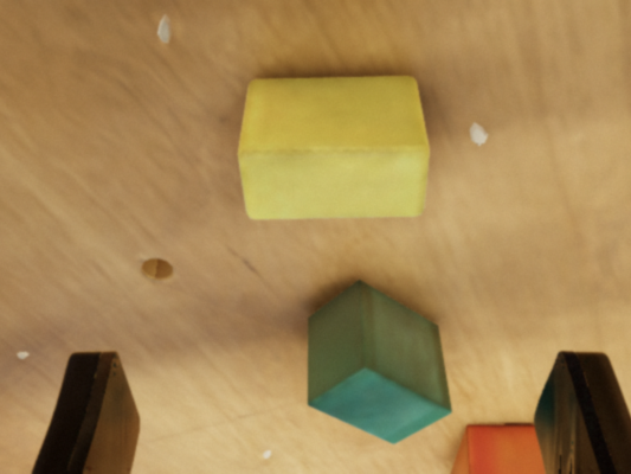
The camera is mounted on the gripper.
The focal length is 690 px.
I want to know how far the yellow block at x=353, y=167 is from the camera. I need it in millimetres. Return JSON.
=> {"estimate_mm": 136}
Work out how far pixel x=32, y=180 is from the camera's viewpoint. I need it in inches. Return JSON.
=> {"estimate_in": 7.0}
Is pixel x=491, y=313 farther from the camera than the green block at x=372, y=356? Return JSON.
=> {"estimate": true}
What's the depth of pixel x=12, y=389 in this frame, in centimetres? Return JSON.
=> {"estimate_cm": 24.3}
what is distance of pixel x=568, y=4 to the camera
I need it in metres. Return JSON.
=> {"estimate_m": 0.143}
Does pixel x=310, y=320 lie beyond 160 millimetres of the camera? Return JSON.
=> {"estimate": true}
